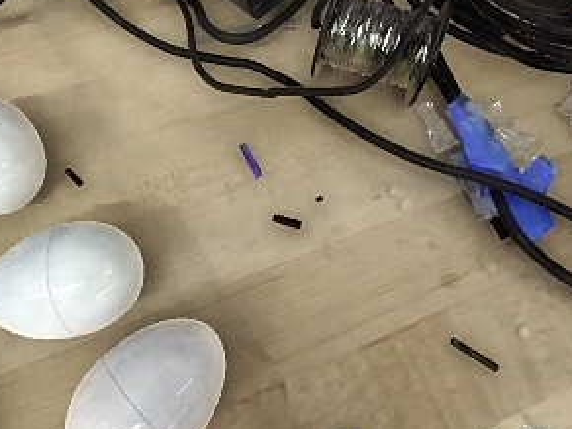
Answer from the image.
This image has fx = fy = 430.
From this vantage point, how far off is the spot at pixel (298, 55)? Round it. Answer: 25 cm
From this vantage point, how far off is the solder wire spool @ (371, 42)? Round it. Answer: 20 cm
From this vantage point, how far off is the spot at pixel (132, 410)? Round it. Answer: 14 cm
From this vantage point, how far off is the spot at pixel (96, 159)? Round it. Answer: 21 cm
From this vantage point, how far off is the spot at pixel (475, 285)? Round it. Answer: 21 cm
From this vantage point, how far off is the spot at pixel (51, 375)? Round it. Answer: 18 cm
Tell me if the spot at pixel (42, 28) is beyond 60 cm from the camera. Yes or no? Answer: no
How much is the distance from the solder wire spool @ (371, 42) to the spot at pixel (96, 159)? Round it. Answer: 15 cm
